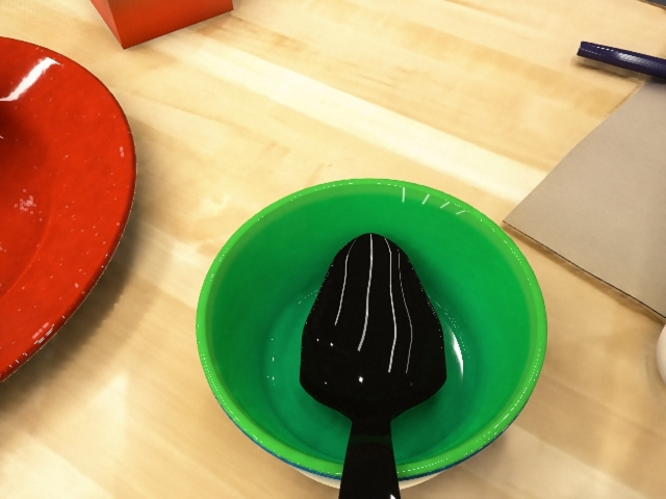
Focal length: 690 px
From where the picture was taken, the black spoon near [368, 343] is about 26.8 cm away.
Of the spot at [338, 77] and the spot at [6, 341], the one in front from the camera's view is the spot at [6, 341].
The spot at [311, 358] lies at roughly 25.9 cm from the camera.
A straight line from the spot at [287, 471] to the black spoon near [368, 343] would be 5.7 cm long.
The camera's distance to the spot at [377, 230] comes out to 28.0 cm.
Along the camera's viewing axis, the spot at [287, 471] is 25.8 cm out.
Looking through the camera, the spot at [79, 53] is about 41.6 cm away.
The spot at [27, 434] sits 27.0 cm from the camera.
